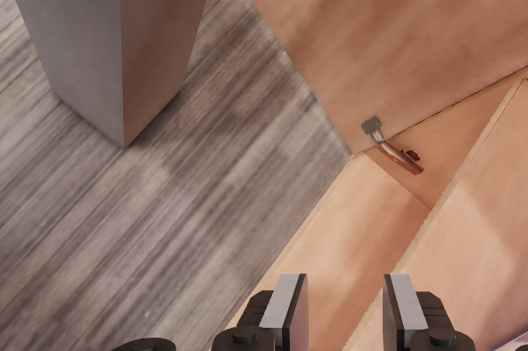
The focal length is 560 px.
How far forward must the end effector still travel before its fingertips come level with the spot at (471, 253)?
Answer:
Still 0.369 metres.
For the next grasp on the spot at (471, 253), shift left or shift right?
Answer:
For the spot at (471, 253), it's right.
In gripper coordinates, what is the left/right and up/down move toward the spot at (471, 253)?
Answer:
Move the gripper 0.113 metres to the right and 0.098 metres down.
